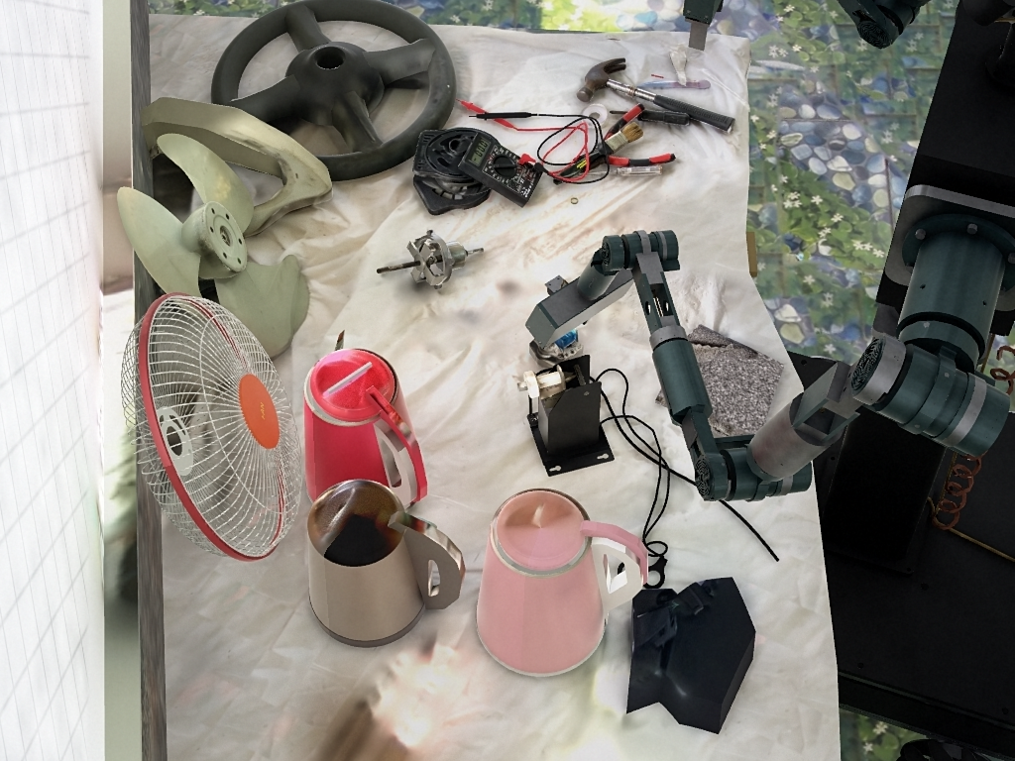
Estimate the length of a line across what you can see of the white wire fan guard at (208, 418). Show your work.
Actual size ≈ 36.2 cm
Edge pixels: (167, 294), (256, 560)
Size in pixels = √((256 - 167)² + (560 - 294)²) = 280 px
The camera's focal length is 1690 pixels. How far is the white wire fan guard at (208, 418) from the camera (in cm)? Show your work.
Distance = focal length × actual size / size in pixels = 1690 × 36.2 / 280 = 218.5 cm
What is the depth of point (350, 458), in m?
2.216
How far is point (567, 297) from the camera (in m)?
2.304
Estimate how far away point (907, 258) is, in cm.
187.1
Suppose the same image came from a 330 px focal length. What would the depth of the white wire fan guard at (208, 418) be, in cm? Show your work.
Distance = focal length × actual size / size in pixels = 330 × 36.2 / 280 = 42.7 cm
